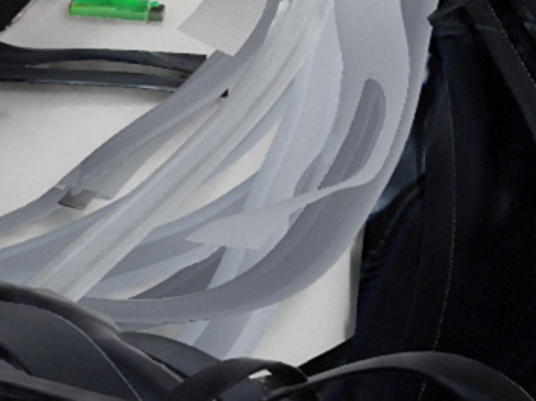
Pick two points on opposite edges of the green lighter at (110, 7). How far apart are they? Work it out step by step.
Physical size ≈ 8.2 cm
Opposite edges: (68, 4), (165, 11)
Apparent size = sqrt((165 - 68)^2 + (11 - 4)^2) = 97 px
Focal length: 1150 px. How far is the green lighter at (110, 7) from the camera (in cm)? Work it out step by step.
Distance from the camera = focal length * physical size / apparent size = 1150 * 8.2 / 97 = 97.2 cm
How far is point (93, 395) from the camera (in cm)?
41.9
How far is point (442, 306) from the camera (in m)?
0.675
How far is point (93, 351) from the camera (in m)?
0.476
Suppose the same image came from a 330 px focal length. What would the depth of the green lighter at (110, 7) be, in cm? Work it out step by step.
Distance from the camera = focal length * physical size / apparent size = 330 * 8.2 / 97 = 27.9 cm
